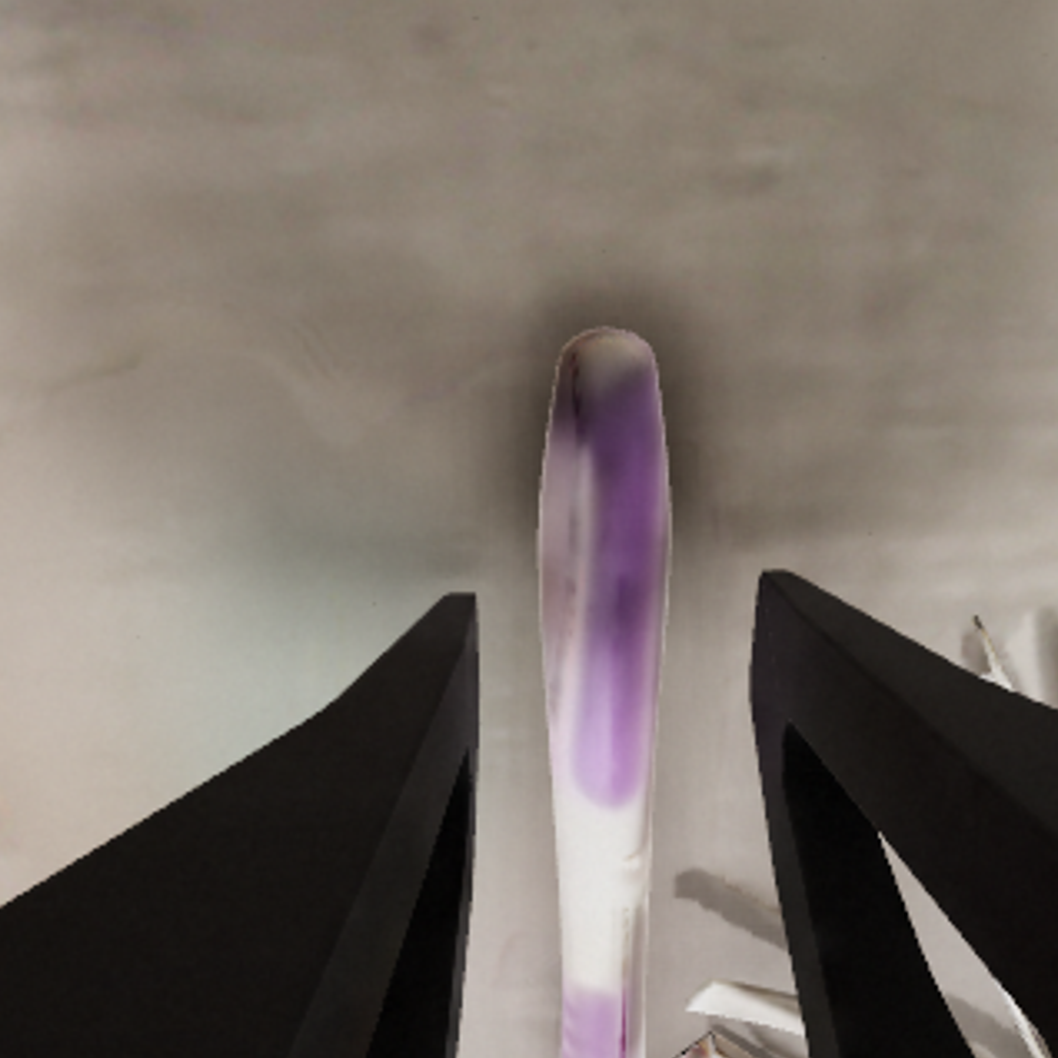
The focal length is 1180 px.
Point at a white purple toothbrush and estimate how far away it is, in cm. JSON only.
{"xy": [623, 623], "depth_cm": 11.3}
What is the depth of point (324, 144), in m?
0.107
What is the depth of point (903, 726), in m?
0.069
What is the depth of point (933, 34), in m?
0.103
